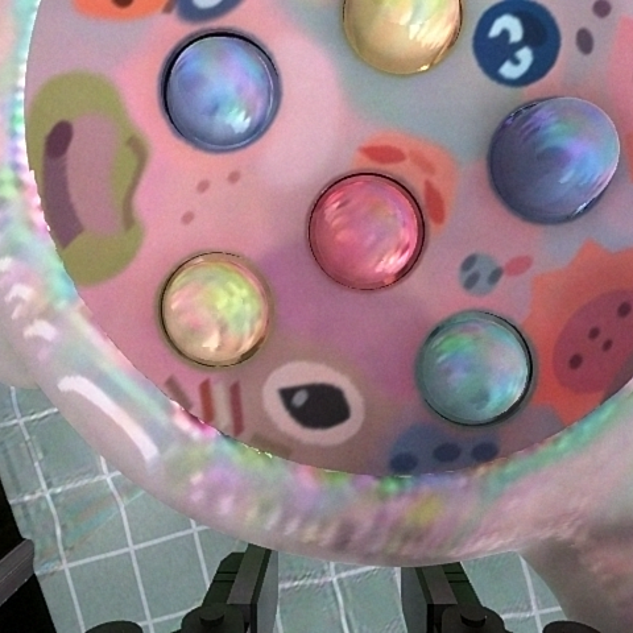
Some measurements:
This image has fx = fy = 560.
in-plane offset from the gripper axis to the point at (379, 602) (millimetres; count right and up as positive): +26, -113
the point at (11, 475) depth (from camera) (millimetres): 337
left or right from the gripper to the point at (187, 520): left
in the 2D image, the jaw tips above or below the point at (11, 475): below
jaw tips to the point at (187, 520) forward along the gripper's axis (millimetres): 184
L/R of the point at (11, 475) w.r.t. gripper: left
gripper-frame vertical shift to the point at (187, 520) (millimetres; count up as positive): -63
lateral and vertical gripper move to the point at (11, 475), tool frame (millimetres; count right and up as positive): -197, -36
